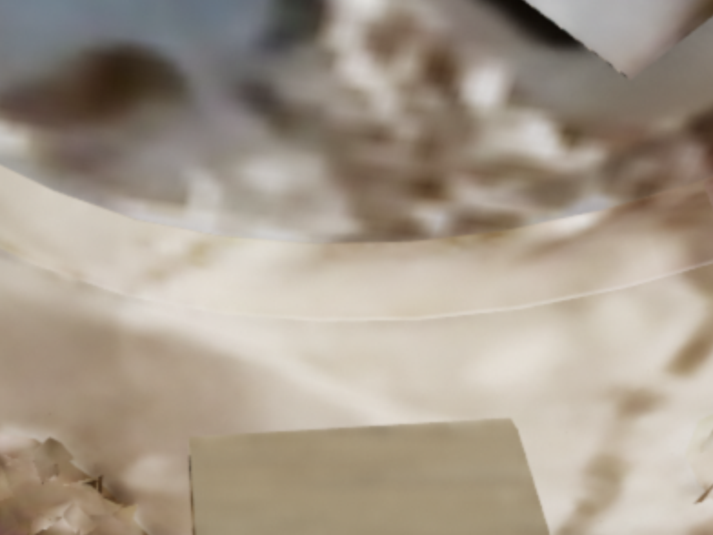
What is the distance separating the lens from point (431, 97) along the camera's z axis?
13.5cm

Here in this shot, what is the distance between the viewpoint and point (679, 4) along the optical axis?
0.123 m

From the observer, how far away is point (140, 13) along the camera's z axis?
0.128 metres

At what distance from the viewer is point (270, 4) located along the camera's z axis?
0.420 ft

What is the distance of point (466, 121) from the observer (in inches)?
5.38
